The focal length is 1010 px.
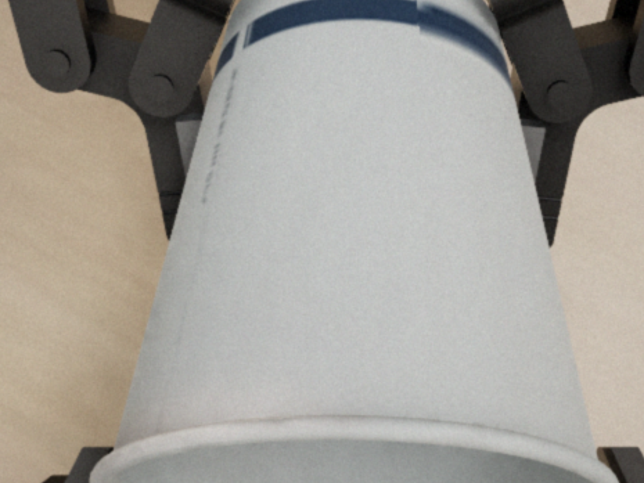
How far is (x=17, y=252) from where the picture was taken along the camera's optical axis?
336 mm

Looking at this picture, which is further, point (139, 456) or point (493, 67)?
point (493, 67)

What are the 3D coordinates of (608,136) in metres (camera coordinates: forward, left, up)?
(0.333, -0.095, 0.035)

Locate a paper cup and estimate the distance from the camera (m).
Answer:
(432, 417), 0.126 m

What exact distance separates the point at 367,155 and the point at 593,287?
0.661 feet

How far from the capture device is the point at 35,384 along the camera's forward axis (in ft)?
1.09

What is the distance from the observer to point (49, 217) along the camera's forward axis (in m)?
0.34

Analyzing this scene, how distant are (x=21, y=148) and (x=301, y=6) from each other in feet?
0.64

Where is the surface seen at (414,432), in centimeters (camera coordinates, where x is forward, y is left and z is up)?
(12.2, -1.1, -2.3)

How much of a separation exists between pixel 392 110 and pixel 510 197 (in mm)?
23

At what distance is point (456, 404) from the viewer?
12.8 centimetres

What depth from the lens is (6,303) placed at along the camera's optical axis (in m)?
0.34

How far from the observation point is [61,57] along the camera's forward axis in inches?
7.25

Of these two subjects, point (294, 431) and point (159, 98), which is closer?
point (294, 431)

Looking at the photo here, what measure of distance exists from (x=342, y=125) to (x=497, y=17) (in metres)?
0.04

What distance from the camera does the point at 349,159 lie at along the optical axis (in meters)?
0.15

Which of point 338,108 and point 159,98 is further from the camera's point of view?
point 159,98

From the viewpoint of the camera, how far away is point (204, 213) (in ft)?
0.51
